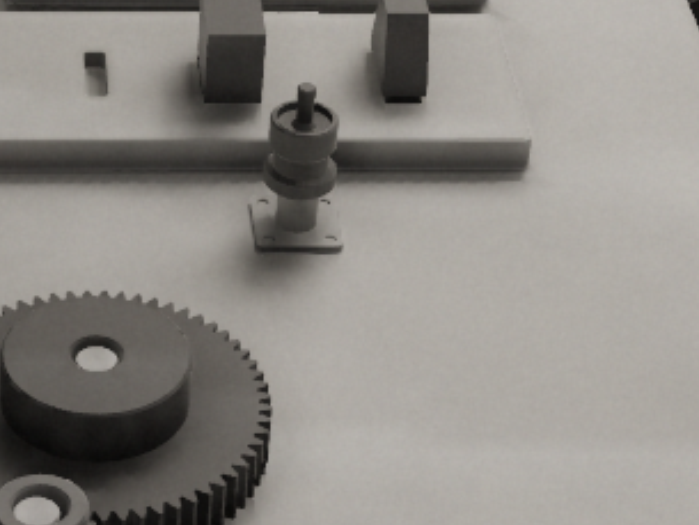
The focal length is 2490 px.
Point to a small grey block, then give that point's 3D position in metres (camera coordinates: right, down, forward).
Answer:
(234, 17), at (-0.024, -0.051, 0.514)

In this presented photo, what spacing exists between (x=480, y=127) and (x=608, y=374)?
0.241 ft

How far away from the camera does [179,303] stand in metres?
0.477

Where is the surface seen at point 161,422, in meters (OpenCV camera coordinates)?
(-0.032, 0.027, 0.426)

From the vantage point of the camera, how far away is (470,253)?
49.8 centimetres

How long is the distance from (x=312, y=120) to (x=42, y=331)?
7.9 cm

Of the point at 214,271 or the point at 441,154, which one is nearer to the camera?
the point at 214,271

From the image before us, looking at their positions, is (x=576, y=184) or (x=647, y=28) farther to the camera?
(x=647, y=28)

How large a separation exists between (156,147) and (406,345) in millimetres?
73

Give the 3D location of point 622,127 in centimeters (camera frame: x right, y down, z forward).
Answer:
(5.9, -2.9, 53.9)

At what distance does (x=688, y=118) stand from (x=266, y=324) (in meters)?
0.121

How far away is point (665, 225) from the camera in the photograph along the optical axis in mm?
511

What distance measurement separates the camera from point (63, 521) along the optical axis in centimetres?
39.7

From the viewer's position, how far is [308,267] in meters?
0.490

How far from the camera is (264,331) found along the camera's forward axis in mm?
473

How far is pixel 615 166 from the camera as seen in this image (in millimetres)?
527

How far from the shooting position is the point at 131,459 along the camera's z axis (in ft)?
1.396

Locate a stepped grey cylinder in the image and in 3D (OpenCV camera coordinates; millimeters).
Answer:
[315, 134], at (-7, -25, 480)
